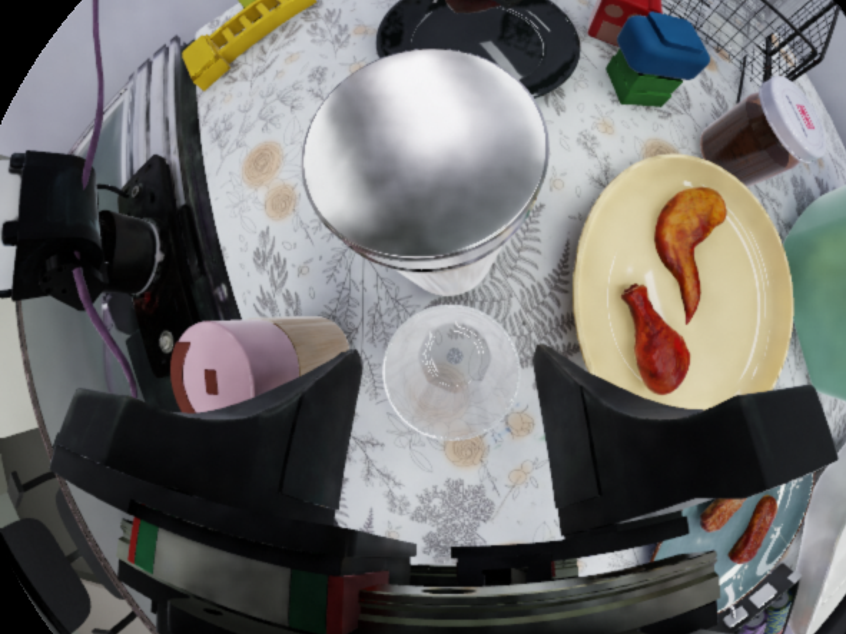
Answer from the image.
Operator: Which is the shorter reach from the fingertips, the clear cup at (430, 357) or the spot at pixel (677, 226)?
Robot: The clear cup at (430, 357).
Operator: What's the lateral misalignment of the yellow toy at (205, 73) relative to the jaws? In inches, please. No need to be exact.
Robot: Left by 9 in.
Operator: Is the spot at pixel (686, 93) left or right of the robot hand?
Robot: Right.
Operator: Tell me the along-axis distance from the gripper's tips to the yellow toy. In inches, please. No need to be exact.
Robot: Roughly 9 in.
Operator: Project the fingertip-to-spot at pixel (686, 93) vector onto the approach axis: how long is it? In inches, please. No need to be exact.
Robot: Roughly 8 in.
Operator: What's the approach-axis offset to the spot at pixel (454, 27) from the fingertips? In inches, please. No need to be exact.
Robot: Roughly 9 in.
